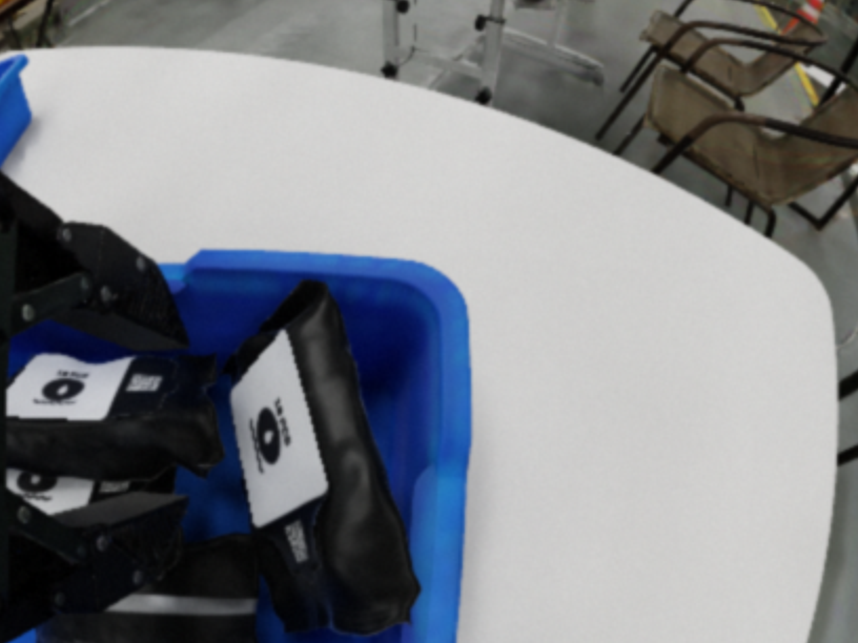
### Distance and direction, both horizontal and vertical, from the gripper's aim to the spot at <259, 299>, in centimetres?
right by 3.6 centimetres / up by 5.4 centimetres

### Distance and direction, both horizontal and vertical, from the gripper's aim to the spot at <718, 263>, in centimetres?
right by 34.5 centimetres / up by 11.4 centimetres

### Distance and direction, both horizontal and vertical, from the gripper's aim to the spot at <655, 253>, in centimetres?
right by 28.4 centimetres / up by 11.6 centimetres

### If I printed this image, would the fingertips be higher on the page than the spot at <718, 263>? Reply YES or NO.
NO

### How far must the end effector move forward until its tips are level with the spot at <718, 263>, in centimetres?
approx. 10.1 centimetres

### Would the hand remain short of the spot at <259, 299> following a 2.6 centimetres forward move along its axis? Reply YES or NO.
NO

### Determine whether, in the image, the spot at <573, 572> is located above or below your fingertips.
below

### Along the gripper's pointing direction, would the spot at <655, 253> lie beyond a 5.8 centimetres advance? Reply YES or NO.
YES

